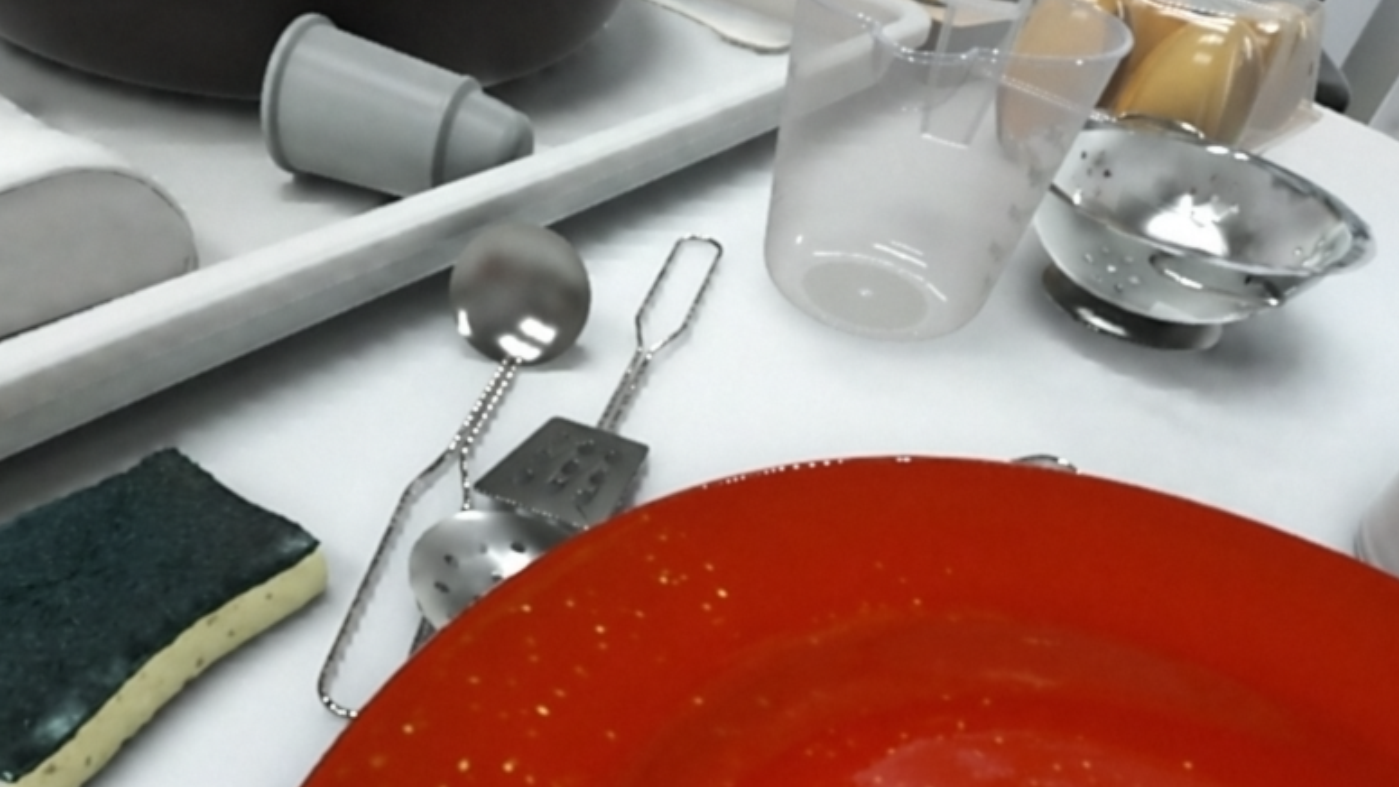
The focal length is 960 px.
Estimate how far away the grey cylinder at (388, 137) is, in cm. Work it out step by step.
Actual size ≈ 3.9 cm
Edge pixels: (368, 187), (420, 61)
Size in pixels = √((420 - 368)² + (187 - 61)²) = 136 px
Depth = focal length · actual size / size in pixels = 960 · 3.9 / 136 = 27.5 cm
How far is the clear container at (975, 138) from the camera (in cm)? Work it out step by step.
Actual size ≈ 7.1 cm
Edge pixels: (778, 131), (1061, 166)
Size in pixels = √((1061 - 778)² + (166 - 131)²) = 285 px
Depth = focal length · actual size / size in pixels = 960 · 7.1 / 285 = 23.9 cm
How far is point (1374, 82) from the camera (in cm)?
116.8
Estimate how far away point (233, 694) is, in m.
0.167
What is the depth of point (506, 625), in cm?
15.8
